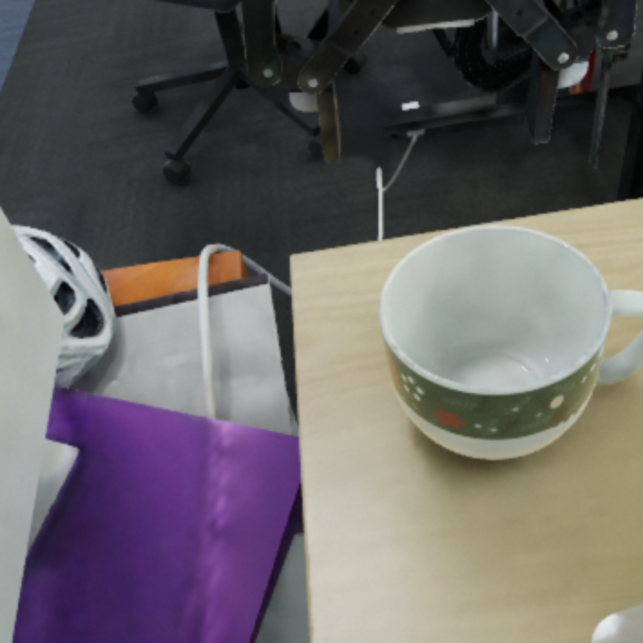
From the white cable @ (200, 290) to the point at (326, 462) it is 30.2 centimetres.
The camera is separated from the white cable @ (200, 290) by 72.2 centimetres.
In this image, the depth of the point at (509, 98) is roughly 176.9 centimetres.
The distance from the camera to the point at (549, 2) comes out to 31.8 centimetres.
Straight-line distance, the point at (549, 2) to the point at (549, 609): 28.4 centimetres.
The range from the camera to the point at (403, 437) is 47.2 centimetres.
